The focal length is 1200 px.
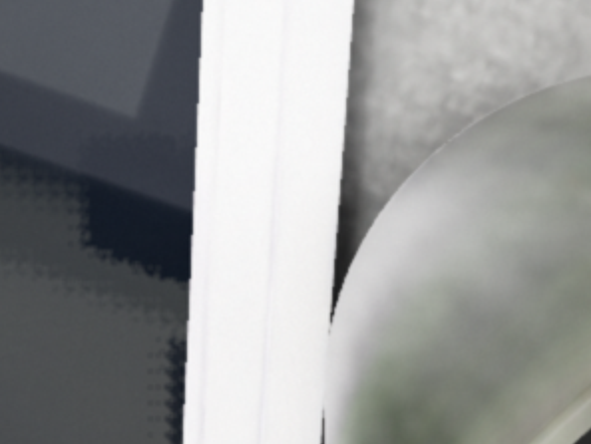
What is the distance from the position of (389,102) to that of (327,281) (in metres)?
0.026

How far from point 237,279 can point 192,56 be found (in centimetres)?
2.9

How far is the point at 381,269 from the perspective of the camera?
12.5 cm

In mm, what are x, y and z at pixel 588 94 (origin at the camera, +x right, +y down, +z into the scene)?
(31, -14, 128)

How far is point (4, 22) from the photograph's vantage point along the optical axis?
0.485 ft

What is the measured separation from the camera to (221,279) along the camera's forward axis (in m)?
0.154

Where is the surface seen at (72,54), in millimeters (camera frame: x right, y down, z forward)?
(-27, -20, 148)

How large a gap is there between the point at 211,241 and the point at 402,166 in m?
0.031

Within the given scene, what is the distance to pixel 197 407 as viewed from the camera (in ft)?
0.514

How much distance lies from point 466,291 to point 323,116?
6.6cm

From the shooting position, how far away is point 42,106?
149 millimetres

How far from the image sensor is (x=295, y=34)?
0.491 ft

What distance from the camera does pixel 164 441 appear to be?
6.20 inches

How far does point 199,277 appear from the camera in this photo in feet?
0.503

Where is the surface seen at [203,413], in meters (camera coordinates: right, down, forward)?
(-0.012, 0.025, 0.157)

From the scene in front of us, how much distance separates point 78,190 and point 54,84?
0.52 inches

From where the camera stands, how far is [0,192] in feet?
0.498
